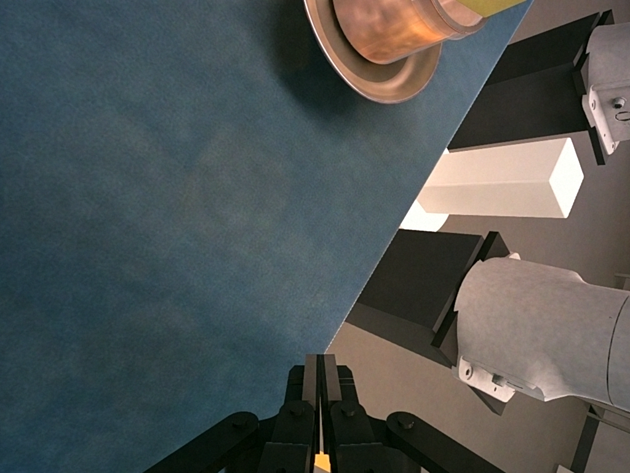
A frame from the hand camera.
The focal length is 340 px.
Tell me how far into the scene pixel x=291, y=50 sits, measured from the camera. 25.9 centimetres.
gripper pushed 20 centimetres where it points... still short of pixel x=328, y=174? No.
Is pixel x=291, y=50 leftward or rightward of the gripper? Pretty sure it's left.
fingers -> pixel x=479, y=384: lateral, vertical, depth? Head 20.6 centimetres right, 16.3 centimetres down and 25.5 centimetres forward.
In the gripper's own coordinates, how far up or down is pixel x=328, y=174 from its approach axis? I'd say 9.5 centimetres up.
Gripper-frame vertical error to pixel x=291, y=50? Pixel x=291, y=50 is 18.7 centimetres up.
